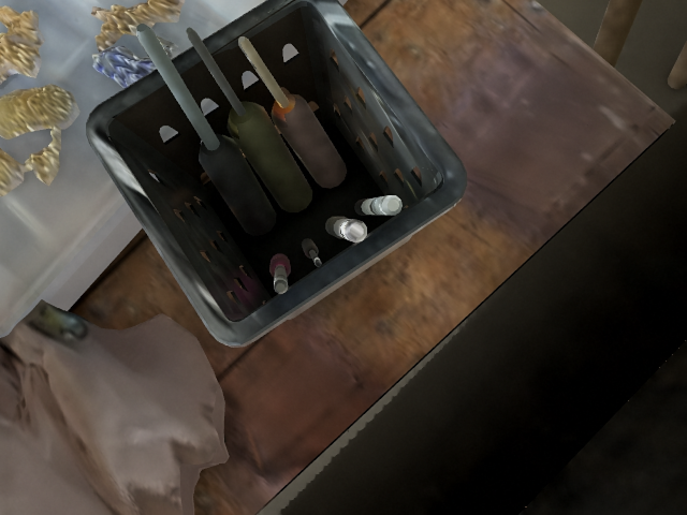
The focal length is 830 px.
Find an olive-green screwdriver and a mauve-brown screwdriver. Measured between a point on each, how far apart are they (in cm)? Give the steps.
Olive-green screwdriver: at (280, 166), depth ≈ 36.3 cm
Mauve-brown screwdriver: at (301, 132), depth ≈ 35.4 cm
Difference across the image ≈ 1.7 cm
Depth difference = 36.3 − 35.4 = 0.9 cm
Straight-line distance = √(difference across the image² + depth difference²) = √(1.7² + 0.9²) = 1.9 cm
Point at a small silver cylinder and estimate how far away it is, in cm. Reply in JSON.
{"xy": [363, 208], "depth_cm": 35.8}
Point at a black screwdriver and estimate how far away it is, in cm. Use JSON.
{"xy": [251, 202], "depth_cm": 37.2}
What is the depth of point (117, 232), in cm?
39.1
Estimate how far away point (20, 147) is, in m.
0.379
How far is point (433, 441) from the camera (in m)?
1.066
